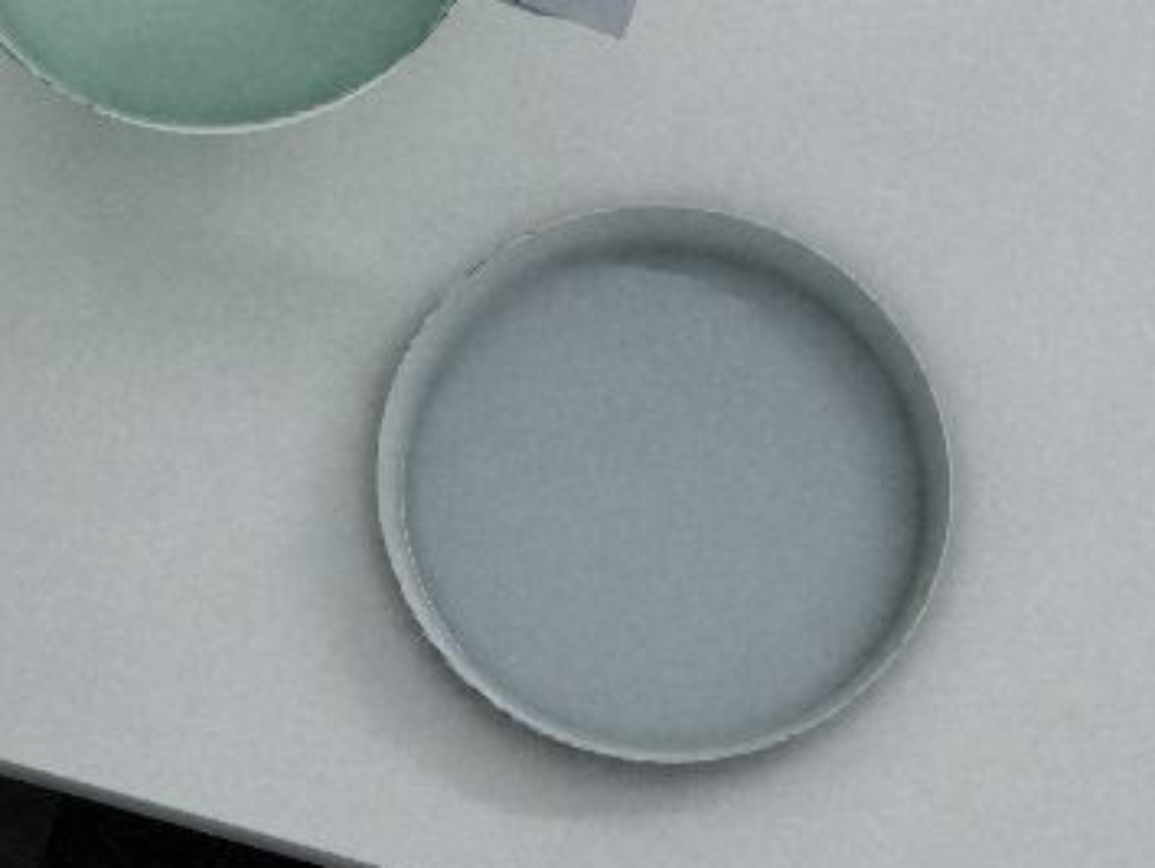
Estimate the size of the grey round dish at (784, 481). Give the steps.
Actual size ≈ 18.5 cm
Opposite edges: (376, 484), (951, 484)
Size in the image = 951 - 376 = 575 px
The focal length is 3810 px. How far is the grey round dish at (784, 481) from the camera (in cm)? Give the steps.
Depth = focal length * actual size / size in the image = 3810 * 18.5 / 575 = 122.6 cm
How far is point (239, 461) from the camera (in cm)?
124.0
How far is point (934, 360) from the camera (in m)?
1.253
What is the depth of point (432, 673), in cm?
121.1
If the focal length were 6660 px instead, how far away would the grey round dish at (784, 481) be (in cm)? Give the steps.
Depth = focal length * actual size / size in the image = 6660 * 18.5 / 575 = 214.3 cm
